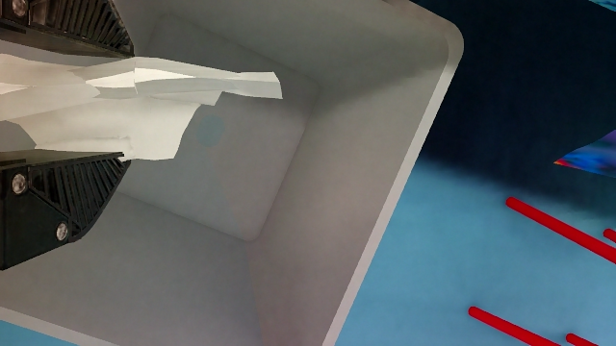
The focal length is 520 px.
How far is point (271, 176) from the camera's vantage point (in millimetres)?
968

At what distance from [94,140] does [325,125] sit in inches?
25.07

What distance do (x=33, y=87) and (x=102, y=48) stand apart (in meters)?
0.02

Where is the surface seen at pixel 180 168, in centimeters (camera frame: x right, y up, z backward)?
(-23.1, 0.8, -94.0)

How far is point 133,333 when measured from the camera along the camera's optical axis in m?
0.45

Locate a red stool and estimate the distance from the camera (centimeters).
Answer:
(607,249), 80.5 centimeters

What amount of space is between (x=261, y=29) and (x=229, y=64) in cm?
22.0

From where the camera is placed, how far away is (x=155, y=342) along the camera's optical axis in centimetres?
44.8

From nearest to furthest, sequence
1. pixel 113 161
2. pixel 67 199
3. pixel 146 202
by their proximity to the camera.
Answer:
pixel 67 199, pixel 113 161, pixel 146 202

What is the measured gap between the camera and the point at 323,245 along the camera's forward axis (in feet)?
1.83

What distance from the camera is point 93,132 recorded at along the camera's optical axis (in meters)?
0.18

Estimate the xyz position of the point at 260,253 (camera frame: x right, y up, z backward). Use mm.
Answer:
(-80, -135, -874)

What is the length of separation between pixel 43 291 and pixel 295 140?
1.901ft

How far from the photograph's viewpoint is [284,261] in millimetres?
698

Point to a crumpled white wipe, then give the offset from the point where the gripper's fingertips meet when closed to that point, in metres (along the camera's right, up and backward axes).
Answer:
(141, 117), offset (0.016, 0.000, 0.004)

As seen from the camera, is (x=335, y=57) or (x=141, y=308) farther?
(x=335, y=57)

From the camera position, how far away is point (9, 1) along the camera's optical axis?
0.382 ft

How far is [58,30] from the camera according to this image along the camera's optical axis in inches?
5.35

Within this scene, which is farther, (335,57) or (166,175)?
(166,175)
